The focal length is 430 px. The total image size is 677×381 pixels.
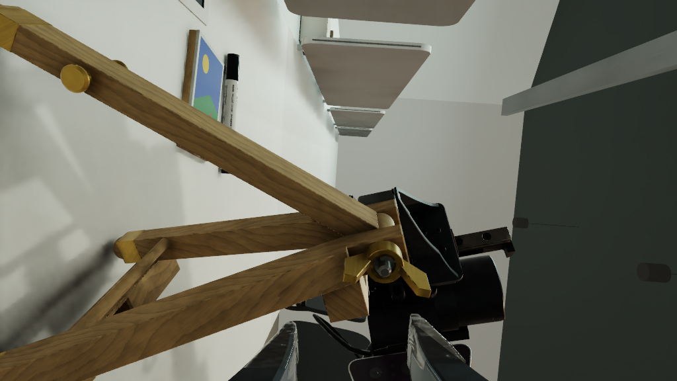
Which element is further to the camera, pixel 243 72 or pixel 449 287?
pixel 243 72

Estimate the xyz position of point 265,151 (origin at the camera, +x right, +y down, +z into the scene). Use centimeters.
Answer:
(-3.4, -1.8, 19.9)

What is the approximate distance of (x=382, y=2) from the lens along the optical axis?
723mm

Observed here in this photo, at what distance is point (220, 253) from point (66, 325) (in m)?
0.097

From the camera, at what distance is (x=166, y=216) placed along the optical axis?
1.222ft

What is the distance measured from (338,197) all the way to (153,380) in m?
0.285

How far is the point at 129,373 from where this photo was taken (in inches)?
12.82

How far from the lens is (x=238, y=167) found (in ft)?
0.609

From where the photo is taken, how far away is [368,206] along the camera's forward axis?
223 millimetres

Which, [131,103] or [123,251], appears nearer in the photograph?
[131,103]

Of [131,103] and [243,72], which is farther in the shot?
[243,72]

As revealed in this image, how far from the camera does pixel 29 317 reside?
216mm

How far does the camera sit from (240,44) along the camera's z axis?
0.571 m

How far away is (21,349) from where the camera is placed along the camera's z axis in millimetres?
172

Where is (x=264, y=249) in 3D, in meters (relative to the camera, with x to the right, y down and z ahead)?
(-0.042, 0.033, 0.240)

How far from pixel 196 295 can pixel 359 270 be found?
7.0cm

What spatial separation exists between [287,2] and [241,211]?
390mm
